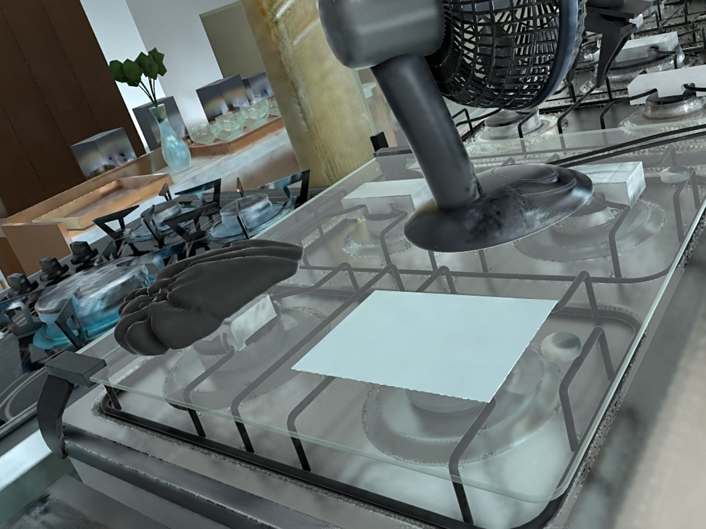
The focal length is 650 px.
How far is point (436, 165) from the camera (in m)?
0.482
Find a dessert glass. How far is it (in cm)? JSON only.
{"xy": [225, 129], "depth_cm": 221.4}
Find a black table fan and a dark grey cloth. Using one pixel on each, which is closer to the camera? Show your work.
Black table fan: pixel (403, 29), depth: about 42.2 cm
Dark grey cloth: pixel (177, 308), depth: about 46.6 cm
Compare the depths: 42.2 < 46.6
Closer to the camera: black table fan
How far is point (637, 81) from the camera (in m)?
0.769
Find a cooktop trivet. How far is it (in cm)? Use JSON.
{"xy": [109, 231], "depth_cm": 104.8}
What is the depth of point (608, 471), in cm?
30.7
